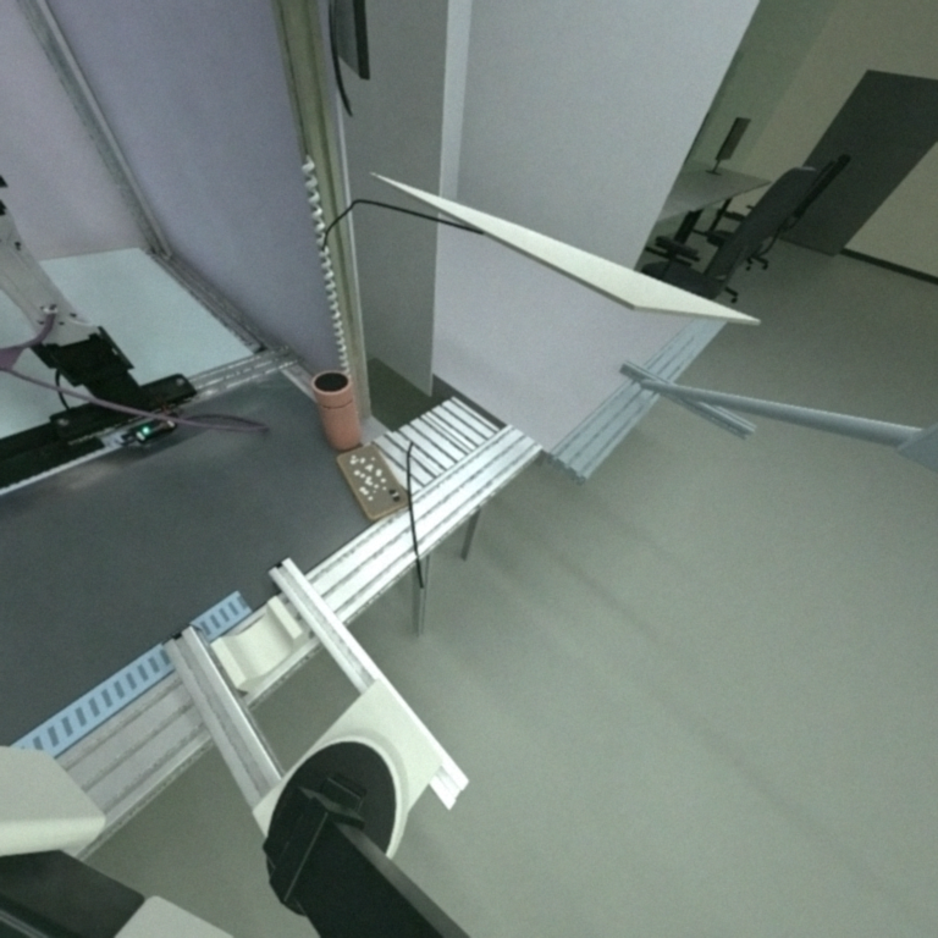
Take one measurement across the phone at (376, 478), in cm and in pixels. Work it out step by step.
Physical size ~ 7.2 cm
Opposite edges: (353, 492), (390, 471)
Apparent size = sqrt((390 - 353)**2 + (492 - 471)**2) = 43 px
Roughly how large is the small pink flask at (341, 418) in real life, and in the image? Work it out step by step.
Physical size ~ 14.0 cm
Opposite edges: (328, 371), (350, 448)
Apparent size = sqrt((350 - 328)**2 + (448 - 371)**2) = 80 px
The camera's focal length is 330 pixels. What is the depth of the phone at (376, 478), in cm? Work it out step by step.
Distance from the camera = focal length * physical size / apparent size = 330 * 7.2 / 43 = 55.3 cm
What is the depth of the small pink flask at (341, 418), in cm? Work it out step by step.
Distance from the camera = focal length * physical size / apparent size = 330 * 14.0 / 80 = 57.8 cm
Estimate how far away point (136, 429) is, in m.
0.590
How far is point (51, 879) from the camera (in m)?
0.072
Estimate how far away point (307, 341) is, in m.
0.715
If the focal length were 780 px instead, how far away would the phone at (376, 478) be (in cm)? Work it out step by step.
Distance from the camera = focal length * physical size / apparent size = 780 * 7.2 / 43 = 130.6 cm
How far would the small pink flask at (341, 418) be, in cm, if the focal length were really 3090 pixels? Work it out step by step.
Distance from the camera = focal length * physical size / apparent size = 3090 * 14.0 / 80 = 540.8 cm
